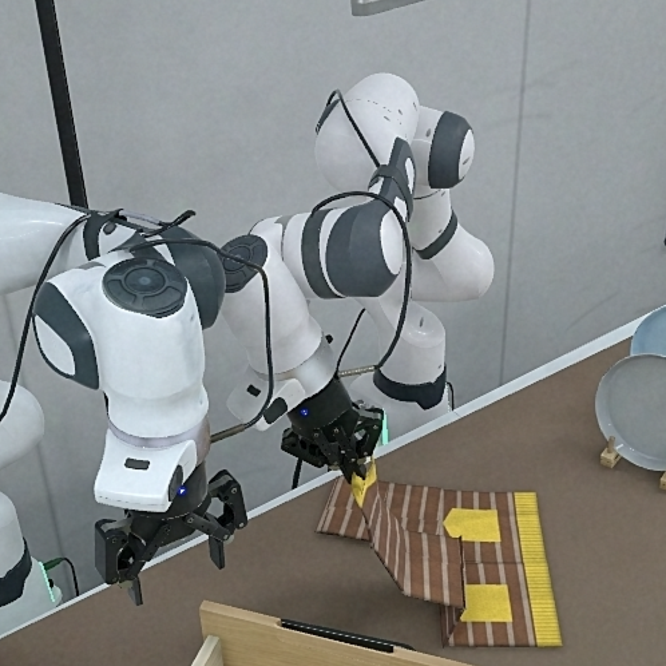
Who is nearer to the camera, the grey plate located at (665, 413) or the point at (504, 167)?
Answer: The grey plate located at (665, 413)
So is the brown striped cloth located at (499, 599) further from the camera than 0.7 meters, would you say? Write 1 for yes and 0 for no.
Answer: 1
How far off is the point at (655, 131) from whoever took this picture?
Answer: 3.02 meters
If you measured straight from the grey plate located at (665, 413) to the point at (655, 131) with a ruler, what would you get?
Answer: 1.37 meters
How much distance lies between the point at (62, 250) and the brown striped cloth located at (499, 599), point to point?
Answer: 0.81 meters
I'd like to know the distance between the point at (504, 167) and the point at (359, 225).
Answer: 1.54 meters
Estimate, in the real 3D scene, the distance from the point at (289, 557) to the point at (159, 459).
Answer: 0.76 meters
